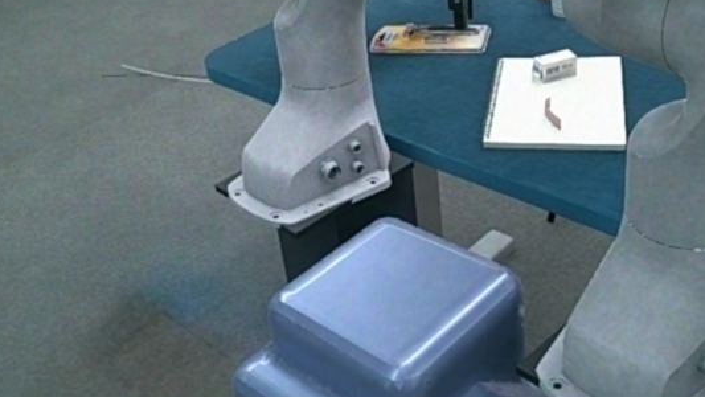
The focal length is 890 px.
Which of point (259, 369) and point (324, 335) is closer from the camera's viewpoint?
point (324, 335)

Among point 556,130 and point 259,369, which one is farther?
point 556,130

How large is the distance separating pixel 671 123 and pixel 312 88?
47.6cm

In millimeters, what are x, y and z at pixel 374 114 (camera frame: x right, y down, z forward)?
(29, -107, 1125)

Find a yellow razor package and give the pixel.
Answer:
(413, 36)

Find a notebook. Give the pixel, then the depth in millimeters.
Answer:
(586, 114), 1209 millimeters

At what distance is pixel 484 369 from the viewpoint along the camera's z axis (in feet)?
3.009

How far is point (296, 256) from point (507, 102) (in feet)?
1.211

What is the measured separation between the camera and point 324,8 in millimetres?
1004

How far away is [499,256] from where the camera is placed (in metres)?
2.111

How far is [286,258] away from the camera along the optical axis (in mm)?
1282

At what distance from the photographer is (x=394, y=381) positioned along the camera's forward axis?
2.738ft

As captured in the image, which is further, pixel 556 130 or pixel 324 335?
pixel 556 130

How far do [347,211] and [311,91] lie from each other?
163mm

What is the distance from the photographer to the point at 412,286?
92.4 centimetres

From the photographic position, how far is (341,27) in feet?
3.381

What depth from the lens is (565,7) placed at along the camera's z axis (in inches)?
29.11

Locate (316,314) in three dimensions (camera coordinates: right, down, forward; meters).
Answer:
(-0.036, 0.116, 0.907)

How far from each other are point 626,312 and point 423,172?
1038 mm
